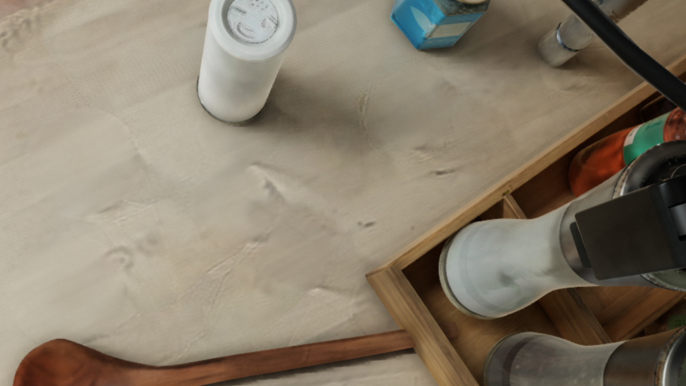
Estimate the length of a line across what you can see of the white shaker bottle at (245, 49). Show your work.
True size ≈ 5.0 cm
Edge pixels: (204, 43), (284, 56)
Size in pixels = sqrt((284 - 204)^2 + (56 - 43)^2) = 81 px
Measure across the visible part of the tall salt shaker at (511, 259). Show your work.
True size ≈ 5.6 cm
Edge pixels: (499, 219), (526, 306)
Size in pixels = sqrt((526 - 499)^2 + (306 - 219)^2) = 91 px
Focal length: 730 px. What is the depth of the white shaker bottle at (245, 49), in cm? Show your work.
Distance = focal length * true size / size in pixels = 730 * 5.0 / 81 = 45.1 cm
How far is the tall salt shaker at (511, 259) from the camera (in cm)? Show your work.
Distance = focal length * true size / size in pixels = 730 * 5.6 / 91 = 44.9 cm
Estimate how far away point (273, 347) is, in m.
0.508
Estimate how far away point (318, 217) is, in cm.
52.2
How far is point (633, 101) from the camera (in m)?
0.510
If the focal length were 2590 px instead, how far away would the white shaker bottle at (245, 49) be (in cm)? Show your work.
Distance = focal length * true size / size in pixels = 2590 * 5.0 / 81 = 159.9 cm
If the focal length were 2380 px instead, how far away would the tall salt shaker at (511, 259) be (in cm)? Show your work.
Distance = focal length * true size / size in pixels = 2380 * 5.6 / 91 = 146.5 cm
